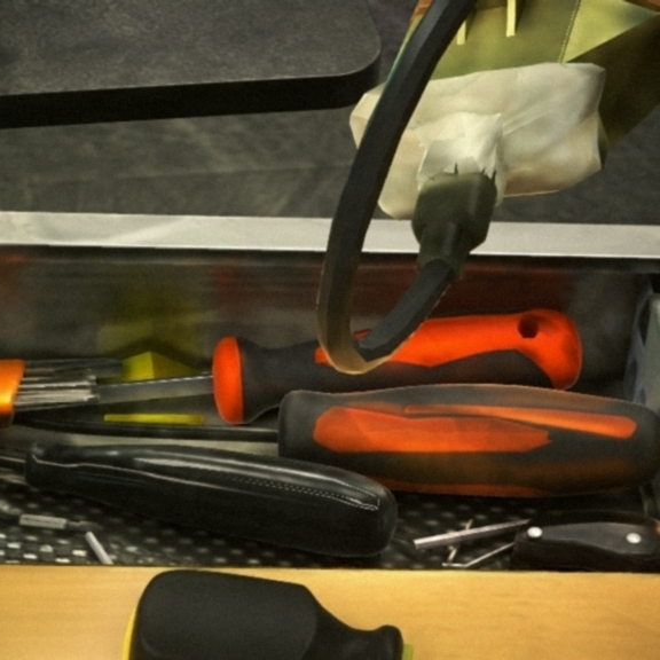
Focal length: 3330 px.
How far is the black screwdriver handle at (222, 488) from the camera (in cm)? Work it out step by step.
Actual size ≈ 10.8 cm
Edge pixels: (28, 450), (396, 523)
Apparent size = √((396 - 28)² + (523 - 450)²) = 375 px
Distance from the camera = focal length × actual size / apparent size = 3330 × 10.8 / 375 = 95.9 cm
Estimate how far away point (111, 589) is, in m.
0.764
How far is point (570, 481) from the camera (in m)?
0.964
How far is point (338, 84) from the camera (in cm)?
114.7
